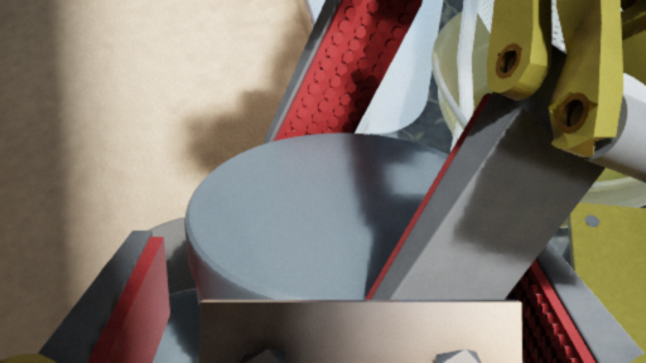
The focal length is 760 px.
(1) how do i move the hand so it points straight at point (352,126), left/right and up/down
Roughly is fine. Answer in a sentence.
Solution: Move the gripper 1 cm right and 2 cm up.
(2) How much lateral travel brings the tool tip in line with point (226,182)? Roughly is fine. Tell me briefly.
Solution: 3 cm left, approximately.
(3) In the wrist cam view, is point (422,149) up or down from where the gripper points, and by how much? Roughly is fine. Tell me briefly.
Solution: 2 cm up relative to the gripper axis.
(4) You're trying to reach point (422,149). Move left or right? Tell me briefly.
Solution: Right for point (422,149).
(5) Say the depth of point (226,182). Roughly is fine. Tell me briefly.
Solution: Depth: 20 cm.
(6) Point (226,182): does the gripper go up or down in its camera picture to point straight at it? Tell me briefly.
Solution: Needs to go up.
